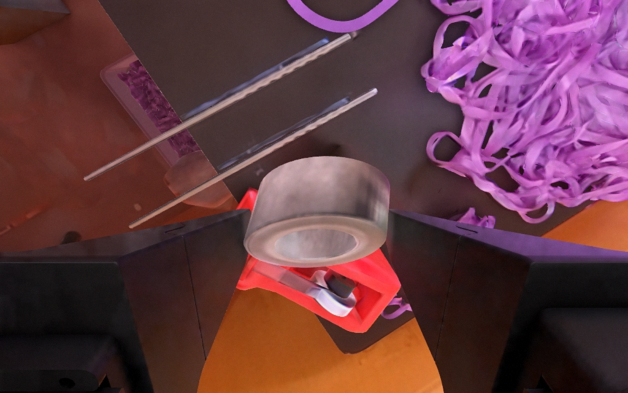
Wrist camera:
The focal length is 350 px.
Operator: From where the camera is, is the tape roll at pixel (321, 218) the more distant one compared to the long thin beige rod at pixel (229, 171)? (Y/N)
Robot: N.
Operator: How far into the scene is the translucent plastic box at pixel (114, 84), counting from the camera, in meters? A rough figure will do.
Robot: 0.77 m.
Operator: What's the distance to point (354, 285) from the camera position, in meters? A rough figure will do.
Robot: 0.29 m.
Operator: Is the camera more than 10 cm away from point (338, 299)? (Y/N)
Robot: Y.
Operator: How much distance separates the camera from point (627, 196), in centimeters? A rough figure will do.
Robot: 41 cm.
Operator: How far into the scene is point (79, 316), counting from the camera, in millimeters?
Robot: 58 mm.
